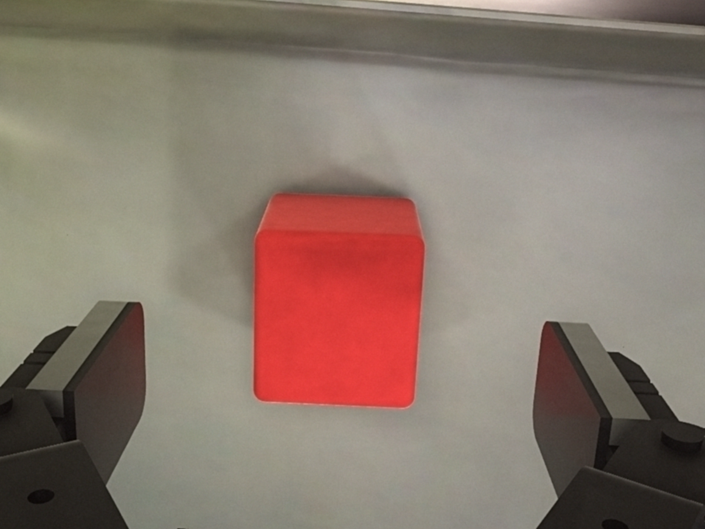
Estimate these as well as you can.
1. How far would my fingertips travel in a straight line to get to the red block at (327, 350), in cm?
My estimate: 3.4 cm.
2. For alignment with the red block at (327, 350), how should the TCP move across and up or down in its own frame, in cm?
Move 0.4 cm left and 1.2 cm down.
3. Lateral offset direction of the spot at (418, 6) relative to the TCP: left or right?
Easy: right.
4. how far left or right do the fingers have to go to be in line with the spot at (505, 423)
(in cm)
4.3 cm right, approximately.
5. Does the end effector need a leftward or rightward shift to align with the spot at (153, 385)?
Easy: left.
